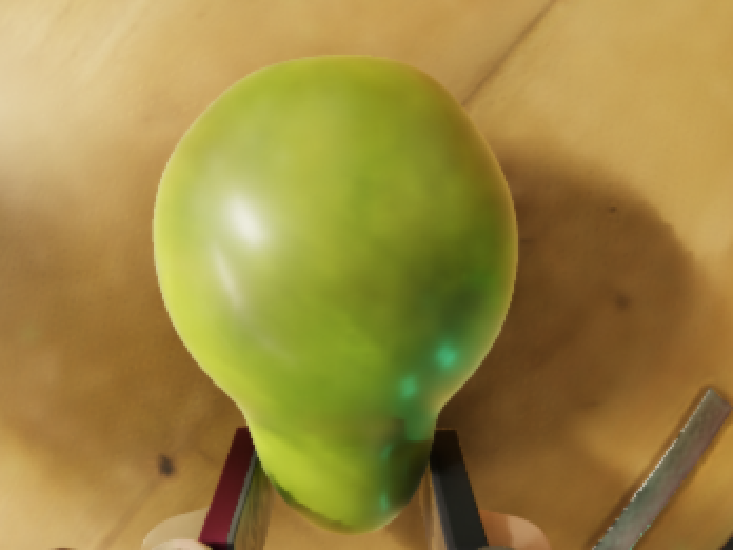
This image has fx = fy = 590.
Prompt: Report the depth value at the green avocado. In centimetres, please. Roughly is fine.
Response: 8

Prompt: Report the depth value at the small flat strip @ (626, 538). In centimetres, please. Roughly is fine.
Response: 14

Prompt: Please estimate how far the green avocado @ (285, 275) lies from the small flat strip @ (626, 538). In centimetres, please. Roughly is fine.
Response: 13

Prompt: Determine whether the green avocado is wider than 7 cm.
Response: No

